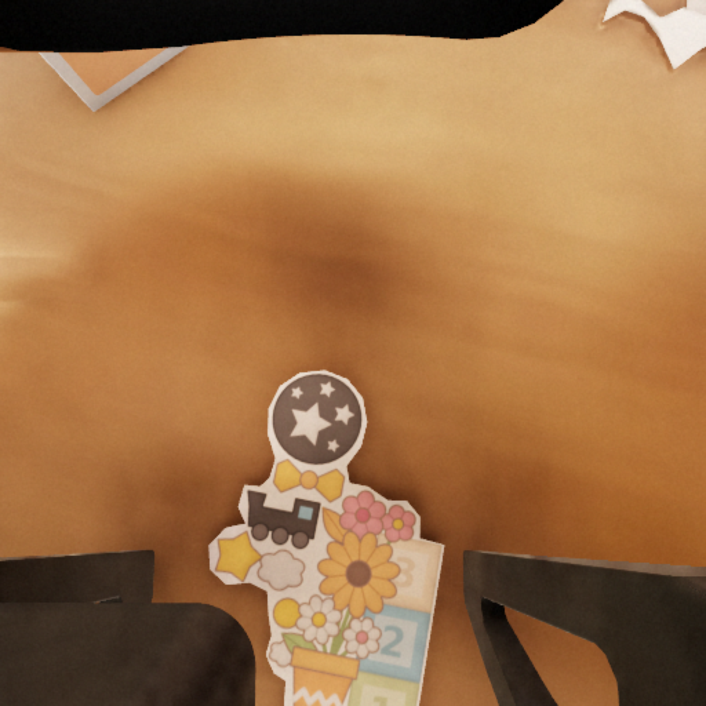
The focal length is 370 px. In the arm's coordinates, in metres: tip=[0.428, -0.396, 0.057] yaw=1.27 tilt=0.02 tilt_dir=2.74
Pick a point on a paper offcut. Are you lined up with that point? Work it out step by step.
Paper offcut: at (674, 29)
Where the gripper would land: (311, 560)
Error right in the image ~ 0.130 m
Error up in the image ~ 0.185 m
Image right, in the arm's axes = (cos(yaw), sin(yaw)) = (cos(1.27), sin(1.27)) = (0.296, 0.955)
Image up, in the arm's axes = (-sin(yaw), cos(yaw)) = (-0.955, 0.296)
Move = error right * image right + error up * image up = 0.130 * (0.296, 0.955) + 0.185 * (-0.955, 0.296) = (-0.138, 0.179) m
Goal = tip + move = (0.428, -0.396) + (-0.138, 0.179) = (0.290, -0.217) m
Distance to move = sqrt((-0.138)**2 + 0.179**2) = 0.226 m
Lined up (within 0.02 m)? 0.226 >= 0.02, so no
